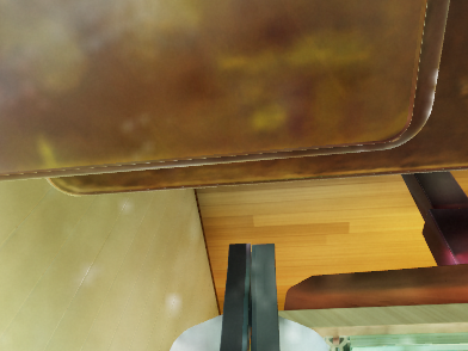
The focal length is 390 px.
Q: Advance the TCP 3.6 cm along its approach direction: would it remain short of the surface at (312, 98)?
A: yep
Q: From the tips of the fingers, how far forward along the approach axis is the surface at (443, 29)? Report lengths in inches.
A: 2.4 in
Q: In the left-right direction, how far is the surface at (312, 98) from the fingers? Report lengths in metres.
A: right by 0.022 m
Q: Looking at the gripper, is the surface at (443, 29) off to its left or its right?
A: right
